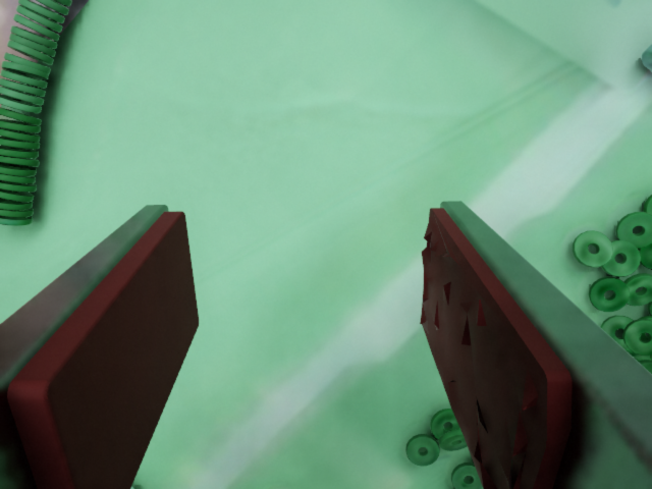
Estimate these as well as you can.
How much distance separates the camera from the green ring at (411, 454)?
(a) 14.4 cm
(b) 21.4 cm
(a)
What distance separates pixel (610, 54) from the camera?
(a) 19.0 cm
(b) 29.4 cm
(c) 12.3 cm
(c)
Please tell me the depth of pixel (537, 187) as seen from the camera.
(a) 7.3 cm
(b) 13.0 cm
(b)
